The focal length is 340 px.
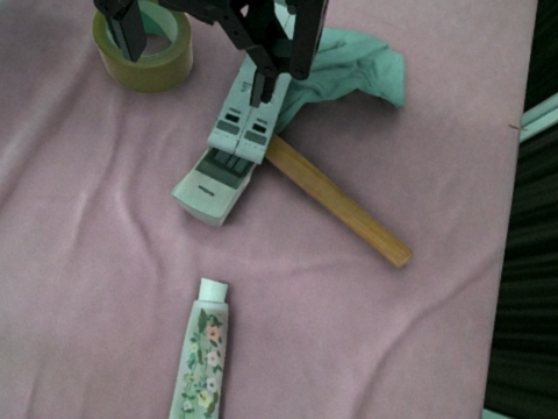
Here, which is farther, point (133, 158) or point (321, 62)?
point (321, 62)

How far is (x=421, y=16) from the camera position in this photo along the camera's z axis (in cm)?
54.4

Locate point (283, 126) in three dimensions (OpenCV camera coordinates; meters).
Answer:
(0.004, -0.100, 0.406)

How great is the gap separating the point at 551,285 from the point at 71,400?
0.871m

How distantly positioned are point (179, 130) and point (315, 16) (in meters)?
0.283

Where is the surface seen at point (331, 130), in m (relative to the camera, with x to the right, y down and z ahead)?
(0.069, -0.104, 0.449)

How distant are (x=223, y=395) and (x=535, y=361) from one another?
0.772 metres

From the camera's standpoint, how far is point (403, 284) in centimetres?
40.6

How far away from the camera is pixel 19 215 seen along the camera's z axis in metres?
0.342

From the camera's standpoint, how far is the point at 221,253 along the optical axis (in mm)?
374

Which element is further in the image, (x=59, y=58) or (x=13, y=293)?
(x=59, y=58)

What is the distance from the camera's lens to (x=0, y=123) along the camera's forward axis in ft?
1.198

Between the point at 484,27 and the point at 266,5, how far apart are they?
0.545 meters

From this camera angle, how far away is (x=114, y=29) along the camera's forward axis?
20.6 cm

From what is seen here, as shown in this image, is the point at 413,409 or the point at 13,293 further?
the point at 413,409

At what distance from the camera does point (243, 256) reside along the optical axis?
0.377m

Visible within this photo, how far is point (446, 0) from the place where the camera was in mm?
567
